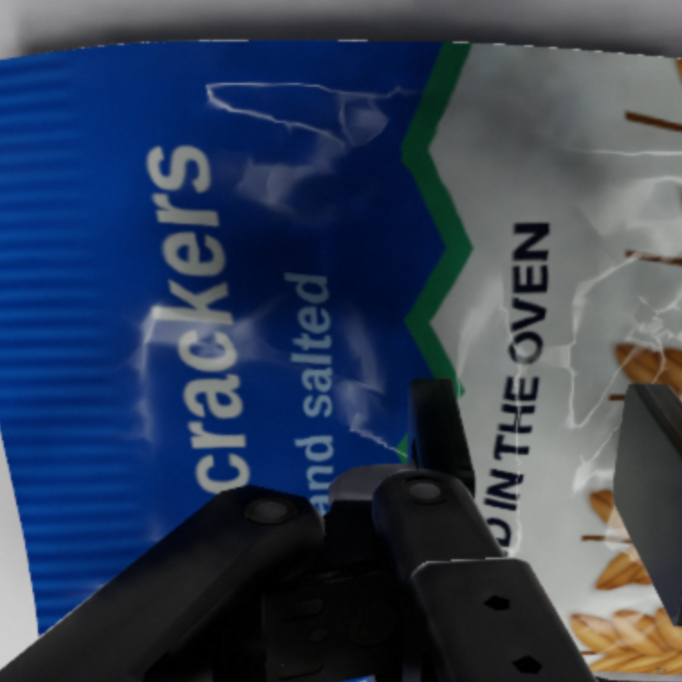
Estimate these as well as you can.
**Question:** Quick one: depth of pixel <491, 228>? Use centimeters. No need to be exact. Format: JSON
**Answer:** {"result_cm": 17}

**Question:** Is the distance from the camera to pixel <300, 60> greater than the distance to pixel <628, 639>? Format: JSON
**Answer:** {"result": false}

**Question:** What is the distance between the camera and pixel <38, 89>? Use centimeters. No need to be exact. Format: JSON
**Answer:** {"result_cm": 17}

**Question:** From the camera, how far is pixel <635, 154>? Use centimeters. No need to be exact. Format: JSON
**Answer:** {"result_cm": 17}

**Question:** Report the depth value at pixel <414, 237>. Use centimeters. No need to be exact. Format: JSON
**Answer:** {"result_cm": 17}

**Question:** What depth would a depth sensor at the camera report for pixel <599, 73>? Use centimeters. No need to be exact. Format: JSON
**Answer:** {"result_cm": 17}

